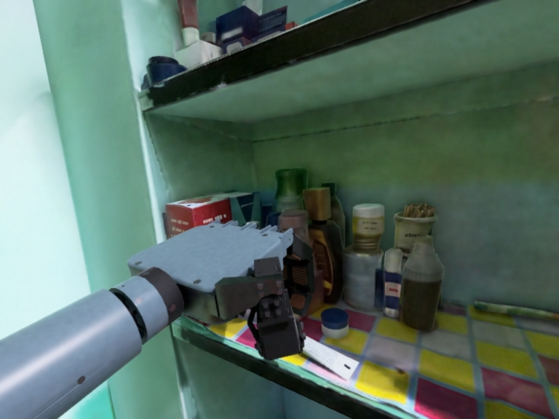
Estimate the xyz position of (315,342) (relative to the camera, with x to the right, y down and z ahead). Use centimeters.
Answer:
(3.9, 14.5, 28.5)

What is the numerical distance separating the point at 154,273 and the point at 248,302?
0.07 m

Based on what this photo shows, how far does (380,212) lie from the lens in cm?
34.0

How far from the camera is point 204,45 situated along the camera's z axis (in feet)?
1.12

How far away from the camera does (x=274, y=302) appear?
16.3cm

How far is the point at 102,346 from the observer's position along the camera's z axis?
0.14 metres

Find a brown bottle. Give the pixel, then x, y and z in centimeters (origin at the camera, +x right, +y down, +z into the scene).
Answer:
(322, 233), at (5.9, 3.2, 36.0)

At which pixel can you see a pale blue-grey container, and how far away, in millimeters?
(362, 263), 348 millimeters

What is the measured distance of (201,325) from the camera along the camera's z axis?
1.156ft

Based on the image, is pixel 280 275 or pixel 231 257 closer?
pixel 280 275

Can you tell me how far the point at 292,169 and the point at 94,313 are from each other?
0.31m

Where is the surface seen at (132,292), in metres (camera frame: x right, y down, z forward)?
(-0.091, 0.051, 0.163)

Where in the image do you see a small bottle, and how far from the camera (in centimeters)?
[415, 270], 29.6 centimeters

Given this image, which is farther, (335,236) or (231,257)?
(335,236)

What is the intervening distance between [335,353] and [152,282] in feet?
0.66

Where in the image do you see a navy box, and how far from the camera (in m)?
(244,25), 0.332 m

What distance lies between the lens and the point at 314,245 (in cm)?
36.6

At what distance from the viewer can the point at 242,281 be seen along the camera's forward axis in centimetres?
15.9

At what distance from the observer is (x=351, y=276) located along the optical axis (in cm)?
36.0

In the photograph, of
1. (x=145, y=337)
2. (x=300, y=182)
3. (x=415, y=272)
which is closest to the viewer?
(x=145, y=337)

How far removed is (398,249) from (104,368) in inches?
12.26
